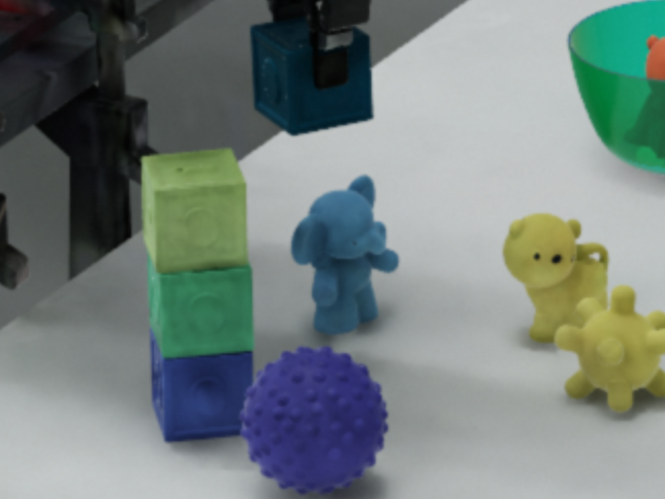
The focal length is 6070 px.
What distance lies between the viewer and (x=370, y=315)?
146.57 inches

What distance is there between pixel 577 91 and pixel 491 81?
6.1cm

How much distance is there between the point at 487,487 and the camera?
3.504 m

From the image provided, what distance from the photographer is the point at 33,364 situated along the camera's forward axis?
367.9 cm

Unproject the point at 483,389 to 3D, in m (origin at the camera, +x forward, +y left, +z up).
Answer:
(3.632, -0.090, -0.083)

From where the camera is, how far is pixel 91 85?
3892 mm

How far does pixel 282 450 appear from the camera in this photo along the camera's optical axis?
345.9 centimetres

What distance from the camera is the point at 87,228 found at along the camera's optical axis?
392.7 cm

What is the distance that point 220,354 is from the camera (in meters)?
3.555

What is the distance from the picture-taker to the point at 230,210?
352.5 centimetres

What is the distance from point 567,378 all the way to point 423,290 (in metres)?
0.162

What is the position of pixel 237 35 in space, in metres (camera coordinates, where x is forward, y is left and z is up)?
(4.533, 0.071, 0.159)
